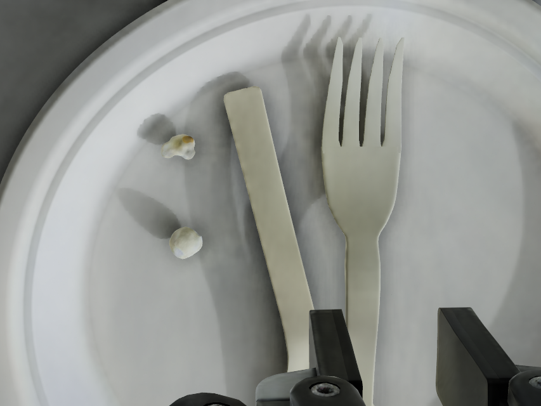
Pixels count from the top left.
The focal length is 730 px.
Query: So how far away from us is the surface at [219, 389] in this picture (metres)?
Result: 0.253 meters
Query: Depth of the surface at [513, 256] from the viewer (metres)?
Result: 0.245 meters
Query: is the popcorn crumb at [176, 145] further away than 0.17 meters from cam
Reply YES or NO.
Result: YES
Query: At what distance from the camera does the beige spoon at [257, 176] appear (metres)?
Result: 0.228 meters
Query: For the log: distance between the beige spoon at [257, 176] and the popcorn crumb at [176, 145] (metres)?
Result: 0.027 meters
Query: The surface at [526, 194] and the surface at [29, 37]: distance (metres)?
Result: 0.166 meters
